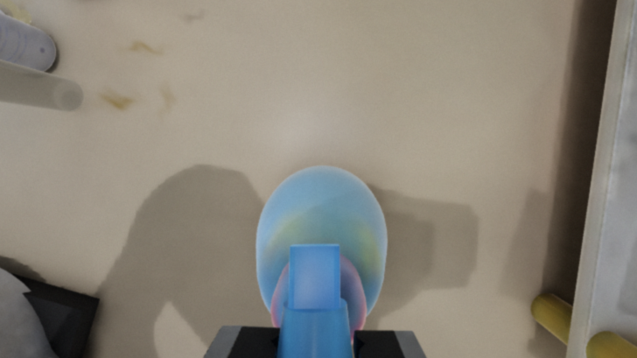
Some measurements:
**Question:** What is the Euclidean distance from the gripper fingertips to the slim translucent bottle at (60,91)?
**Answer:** 27 cm

